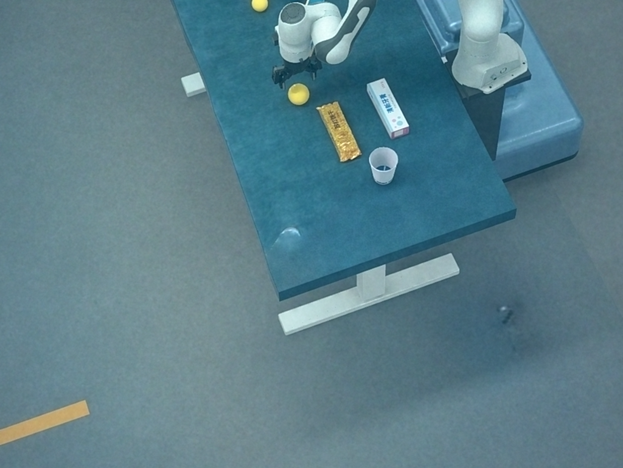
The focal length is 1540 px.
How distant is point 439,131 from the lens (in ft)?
14.827

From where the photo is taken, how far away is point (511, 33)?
4.762m

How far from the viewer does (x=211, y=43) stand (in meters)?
4.696

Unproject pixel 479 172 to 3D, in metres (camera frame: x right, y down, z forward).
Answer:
(0.485, -0.178, 4.449)

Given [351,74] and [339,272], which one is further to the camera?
[351,74]

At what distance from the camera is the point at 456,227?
4363 mm

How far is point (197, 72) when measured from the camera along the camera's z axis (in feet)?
17.995

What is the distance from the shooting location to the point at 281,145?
451.2 centimetres

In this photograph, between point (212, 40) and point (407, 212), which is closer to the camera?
point (407, 212)

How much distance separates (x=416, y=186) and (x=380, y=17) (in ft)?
1.994

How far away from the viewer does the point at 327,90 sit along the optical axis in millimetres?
4601

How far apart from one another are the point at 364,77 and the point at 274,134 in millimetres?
333

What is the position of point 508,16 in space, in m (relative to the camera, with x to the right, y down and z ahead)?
(0.604, -0.665, 4.729)

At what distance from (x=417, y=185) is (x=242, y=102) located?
0.588 metres

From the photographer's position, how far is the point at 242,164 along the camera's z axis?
14.713ft

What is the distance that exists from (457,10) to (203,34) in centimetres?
77.7
